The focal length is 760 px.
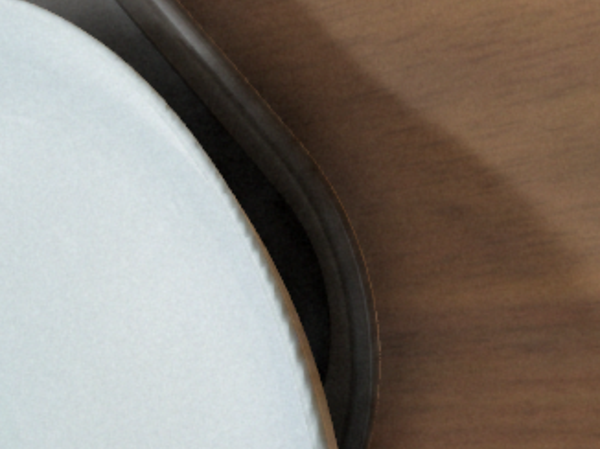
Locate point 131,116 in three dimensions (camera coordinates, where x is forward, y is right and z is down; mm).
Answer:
(125, -28, -18)

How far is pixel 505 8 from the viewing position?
119 mm

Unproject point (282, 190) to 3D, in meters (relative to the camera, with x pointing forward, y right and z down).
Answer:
(0.127, -0.003, -0.006)

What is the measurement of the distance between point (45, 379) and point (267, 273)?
0.062 m

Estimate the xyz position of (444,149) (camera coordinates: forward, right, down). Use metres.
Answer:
(0.123, 0.024, -0.012)

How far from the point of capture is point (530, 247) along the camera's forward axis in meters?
0.118

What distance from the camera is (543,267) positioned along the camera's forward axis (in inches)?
4.64

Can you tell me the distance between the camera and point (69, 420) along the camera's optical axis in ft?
0.422

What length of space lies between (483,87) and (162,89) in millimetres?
58

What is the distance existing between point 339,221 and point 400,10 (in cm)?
4.1

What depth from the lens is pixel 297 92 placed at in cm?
13.3

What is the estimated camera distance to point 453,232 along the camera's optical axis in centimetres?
12.3

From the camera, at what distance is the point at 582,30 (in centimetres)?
11.4

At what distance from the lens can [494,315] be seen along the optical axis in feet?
0.397

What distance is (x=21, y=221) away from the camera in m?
0.139
